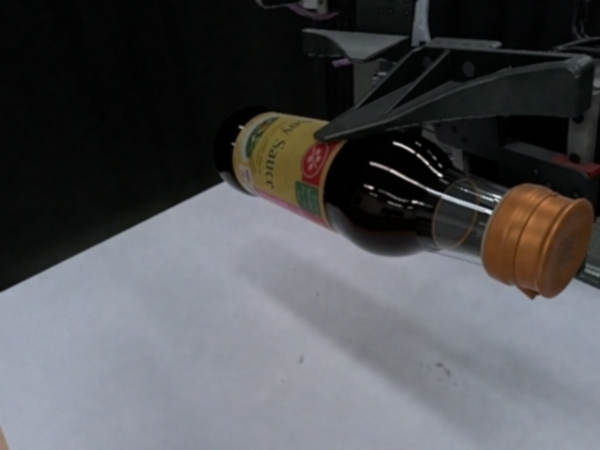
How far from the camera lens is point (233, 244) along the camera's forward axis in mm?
559

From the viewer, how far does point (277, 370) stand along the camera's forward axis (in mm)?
403

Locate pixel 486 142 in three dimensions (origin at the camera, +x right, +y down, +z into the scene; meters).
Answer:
(0.101, -0.045, 0.241)

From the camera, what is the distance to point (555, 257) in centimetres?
16.3

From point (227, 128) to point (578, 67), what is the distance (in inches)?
8.21

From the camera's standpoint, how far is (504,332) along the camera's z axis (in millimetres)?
416

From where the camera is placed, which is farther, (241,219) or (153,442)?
(241,219)

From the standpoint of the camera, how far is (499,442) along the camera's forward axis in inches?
13.18

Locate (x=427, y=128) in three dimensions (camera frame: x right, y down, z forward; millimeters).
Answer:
(186, -140, 646)

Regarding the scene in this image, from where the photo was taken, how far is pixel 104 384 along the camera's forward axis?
1.334 ft

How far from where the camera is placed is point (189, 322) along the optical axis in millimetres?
459

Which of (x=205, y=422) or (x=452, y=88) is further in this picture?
(x=205, y=422)

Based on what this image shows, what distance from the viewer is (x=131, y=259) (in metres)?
0.55

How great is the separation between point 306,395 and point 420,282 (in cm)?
17.8

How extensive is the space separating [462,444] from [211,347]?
0.769 ft

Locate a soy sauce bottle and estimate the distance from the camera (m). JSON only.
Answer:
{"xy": [262, 154], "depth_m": 0.273}

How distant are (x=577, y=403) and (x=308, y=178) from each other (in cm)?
29.8

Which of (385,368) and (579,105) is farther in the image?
(385,368)
